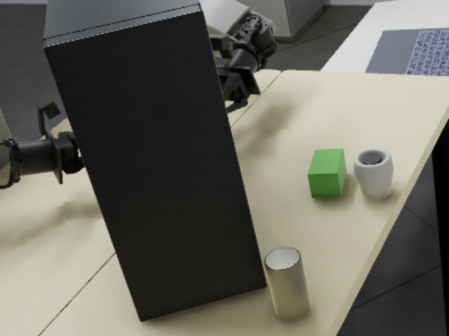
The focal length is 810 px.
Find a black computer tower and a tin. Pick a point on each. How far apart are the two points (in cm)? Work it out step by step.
Black computer tower: pixel (165, 237), depth ~ 107.1 cm
Tin: pixel (290, 273), depth ~ 105.0 cm
Difference in the image plane ~ 17.2 cm
Depth difference = 107.1 - 105.0 = 2.1 cm
Distance = sqrt(difference in the image plane**2 + depth difference**2) = sqrt(17.2**2 + 2.1**2) = 17.3 cm
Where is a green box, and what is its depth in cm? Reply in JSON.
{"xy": [329, 178], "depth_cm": 130.9}
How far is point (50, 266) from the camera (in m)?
1.28
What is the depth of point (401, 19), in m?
2.39
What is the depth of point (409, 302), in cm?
225.7
